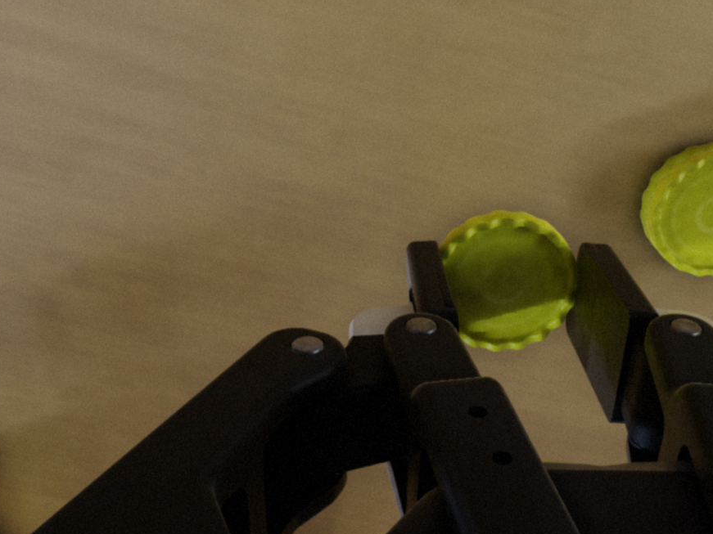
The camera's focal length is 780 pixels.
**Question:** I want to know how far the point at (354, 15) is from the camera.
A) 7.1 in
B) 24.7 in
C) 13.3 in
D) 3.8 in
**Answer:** A) 7.1 in

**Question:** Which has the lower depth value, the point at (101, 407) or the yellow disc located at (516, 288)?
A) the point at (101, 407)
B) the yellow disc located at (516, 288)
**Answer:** B) the yellow disc located at (516, 288)

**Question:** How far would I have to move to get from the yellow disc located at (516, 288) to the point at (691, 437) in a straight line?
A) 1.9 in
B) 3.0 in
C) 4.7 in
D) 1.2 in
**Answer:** B) 3.0 in

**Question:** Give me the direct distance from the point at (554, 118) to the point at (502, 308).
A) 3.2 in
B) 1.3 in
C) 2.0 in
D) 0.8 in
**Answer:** C) 2.0 in

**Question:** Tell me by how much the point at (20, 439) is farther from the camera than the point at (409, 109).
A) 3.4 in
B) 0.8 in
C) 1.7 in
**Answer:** C) 1.7 in

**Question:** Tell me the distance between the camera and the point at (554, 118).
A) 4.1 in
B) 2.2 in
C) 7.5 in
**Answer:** C) 7.5 in

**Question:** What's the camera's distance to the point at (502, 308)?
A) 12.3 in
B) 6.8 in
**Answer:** B) 6.8 in

